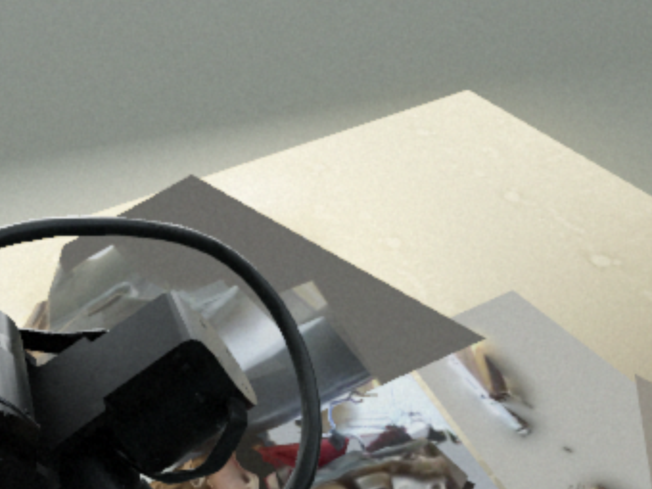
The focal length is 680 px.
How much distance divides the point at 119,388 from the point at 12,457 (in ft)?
0.170

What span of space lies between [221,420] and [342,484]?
23.5cm

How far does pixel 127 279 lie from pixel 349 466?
258mm

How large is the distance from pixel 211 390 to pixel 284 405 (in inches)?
9.82

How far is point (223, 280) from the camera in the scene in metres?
0.658

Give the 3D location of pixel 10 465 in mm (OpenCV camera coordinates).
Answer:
(-125, 88, 261)

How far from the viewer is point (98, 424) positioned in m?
0.291

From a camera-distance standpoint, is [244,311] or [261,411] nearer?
[261,411]

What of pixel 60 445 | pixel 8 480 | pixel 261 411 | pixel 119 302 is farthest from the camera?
pixel 119 302

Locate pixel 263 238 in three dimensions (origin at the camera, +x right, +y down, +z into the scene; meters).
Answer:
(-0.065, -0.005, 0.691)

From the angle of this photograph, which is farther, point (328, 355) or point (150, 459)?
point (328, 355)

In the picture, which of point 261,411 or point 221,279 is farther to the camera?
point 221,279

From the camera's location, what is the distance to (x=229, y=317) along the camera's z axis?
629 millimetres

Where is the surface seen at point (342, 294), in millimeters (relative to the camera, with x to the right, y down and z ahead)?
(14, 47, 642)

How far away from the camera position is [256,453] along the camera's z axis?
0.582m

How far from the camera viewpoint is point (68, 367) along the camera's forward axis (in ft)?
1.028

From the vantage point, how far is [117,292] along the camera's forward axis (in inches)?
23.84

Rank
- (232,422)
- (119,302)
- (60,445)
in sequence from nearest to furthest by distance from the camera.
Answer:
(60,445) → (232,422) → (119,302)

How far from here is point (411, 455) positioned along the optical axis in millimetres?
546

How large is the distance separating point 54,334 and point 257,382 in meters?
0.249

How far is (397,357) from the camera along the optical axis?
0.597 m

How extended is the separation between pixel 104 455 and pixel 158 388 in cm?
5.0

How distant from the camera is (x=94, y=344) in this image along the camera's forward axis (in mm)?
316
